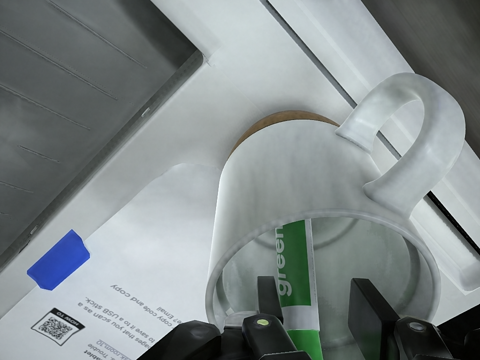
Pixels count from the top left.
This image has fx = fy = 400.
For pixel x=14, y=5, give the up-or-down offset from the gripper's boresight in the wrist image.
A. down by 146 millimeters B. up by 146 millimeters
B

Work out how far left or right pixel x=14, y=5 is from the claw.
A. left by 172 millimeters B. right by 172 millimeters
A

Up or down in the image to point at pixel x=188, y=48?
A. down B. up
B

